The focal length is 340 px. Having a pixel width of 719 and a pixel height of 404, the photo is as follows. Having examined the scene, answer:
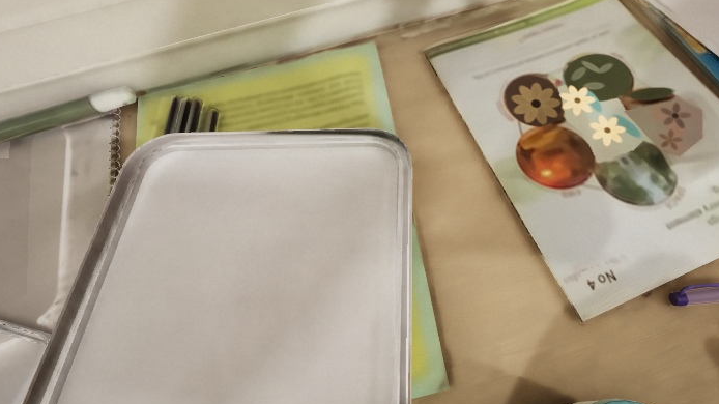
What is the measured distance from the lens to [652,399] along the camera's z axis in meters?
0.156

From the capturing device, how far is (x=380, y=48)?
0.306 m

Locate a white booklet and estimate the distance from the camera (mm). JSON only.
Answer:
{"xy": [551, 110], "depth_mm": 237}

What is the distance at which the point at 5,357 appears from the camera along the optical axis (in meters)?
0.243

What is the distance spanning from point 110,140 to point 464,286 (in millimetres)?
302

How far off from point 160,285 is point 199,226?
2.5cm

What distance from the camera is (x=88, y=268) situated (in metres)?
0.150

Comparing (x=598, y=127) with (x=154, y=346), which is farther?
(x=598, y=127)

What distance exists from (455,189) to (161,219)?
0.554ft

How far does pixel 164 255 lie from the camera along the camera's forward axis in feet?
0.490

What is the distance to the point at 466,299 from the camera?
200mm

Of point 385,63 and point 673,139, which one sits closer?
point 673,139

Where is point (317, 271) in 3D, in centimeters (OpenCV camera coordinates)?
(-1.4, 2.7, 13.3)

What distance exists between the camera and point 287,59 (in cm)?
32.3

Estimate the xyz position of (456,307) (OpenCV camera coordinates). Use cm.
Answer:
(6.2, 6.5, 20.0)

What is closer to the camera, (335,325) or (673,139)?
(335,325)

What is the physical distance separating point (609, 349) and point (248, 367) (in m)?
0.187

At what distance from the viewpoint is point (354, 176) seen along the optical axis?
148 millimetres
